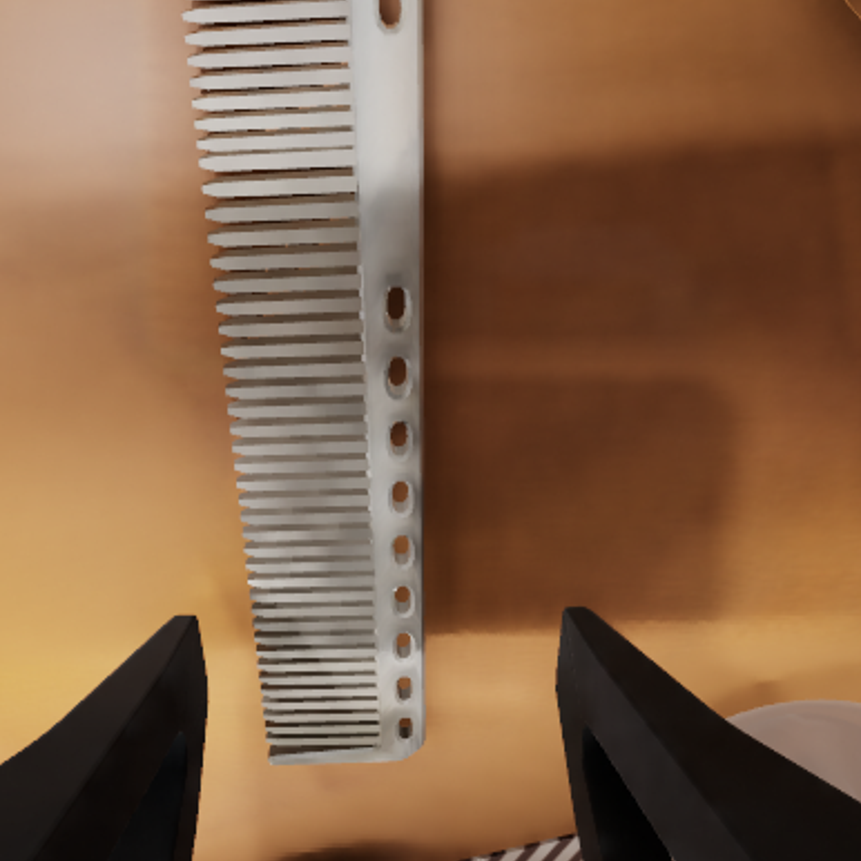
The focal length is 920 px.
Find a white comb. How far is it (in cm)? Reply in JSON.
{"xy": [349, 563], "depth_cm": 14.3}
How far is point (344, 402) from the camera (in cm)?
12.7
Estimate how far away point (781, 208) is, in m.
0.12
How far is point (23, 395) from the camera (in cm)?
13.1
